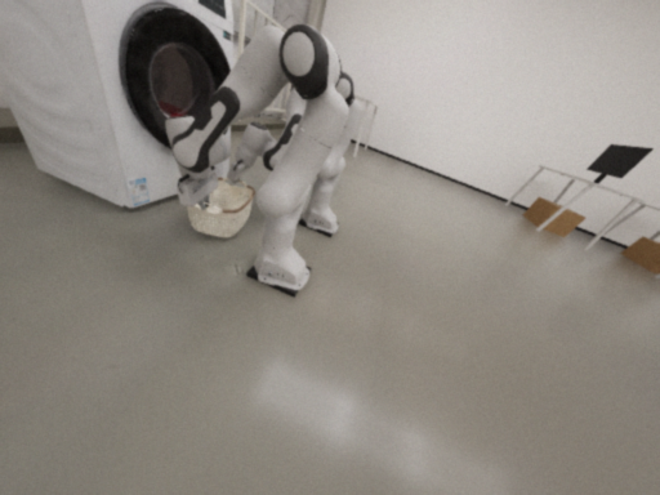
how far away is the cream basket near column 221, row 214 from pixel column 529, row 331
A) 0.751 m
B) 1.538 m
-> B) 1.538 m
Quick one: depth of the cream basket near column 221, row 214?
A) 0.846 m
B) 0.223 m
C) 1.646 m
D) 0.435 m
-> A) 0.846 m
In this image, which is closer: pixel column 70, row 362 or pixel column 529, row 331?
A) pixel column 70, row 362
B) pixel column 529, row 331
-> A) pixel column 70, row 362
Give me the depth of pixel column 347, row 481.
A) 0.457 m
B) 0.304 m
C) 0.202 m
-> A) 0.457 m
